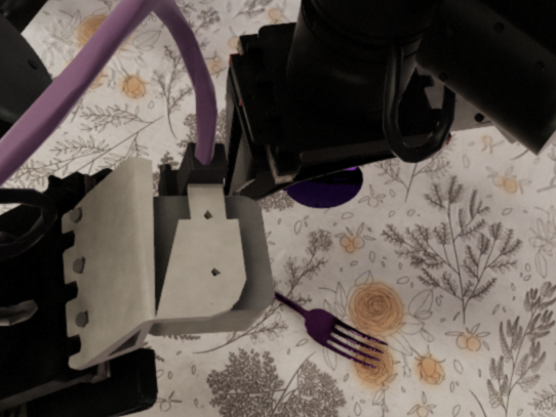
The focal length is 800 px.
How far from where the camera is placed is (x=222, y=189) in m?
0.266

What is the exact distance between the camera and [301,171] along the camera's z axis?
0.436 meters

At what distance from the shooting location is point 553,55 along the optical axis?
0.885 ft

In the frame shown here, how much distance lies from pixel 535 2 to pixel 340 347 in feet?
1.079

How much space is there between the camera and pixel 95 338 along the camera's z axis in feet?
0.866

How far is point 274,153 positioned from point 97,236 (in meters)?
0.115

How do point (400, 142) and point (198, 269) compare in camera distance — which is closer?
point (198, 269)

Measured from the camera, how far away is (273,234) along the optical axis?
1.901 ft

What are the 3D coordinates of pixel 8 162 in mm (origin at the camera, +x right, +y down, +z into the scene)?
(-50, -9, 149)

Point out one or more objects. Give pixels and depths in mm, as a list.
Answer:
- dark purple fork (323,325): 548 mm

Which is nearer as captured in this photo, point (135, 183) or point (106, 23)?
point (106, 23)

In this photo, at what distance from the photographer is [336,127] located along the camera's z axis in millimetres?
371

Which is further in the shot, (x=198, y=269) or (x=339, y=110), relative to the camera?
(x=339, y=110)

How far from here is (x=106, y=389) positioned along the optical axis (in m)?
0.290

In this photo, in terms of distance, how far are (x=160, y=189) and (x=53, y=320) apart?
60mm

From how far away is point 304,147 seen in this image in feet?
1.193

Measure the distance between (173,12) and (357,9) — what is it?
123mm

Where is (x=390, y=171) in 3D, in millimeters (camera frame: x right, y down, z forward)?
(87, -28, 620)
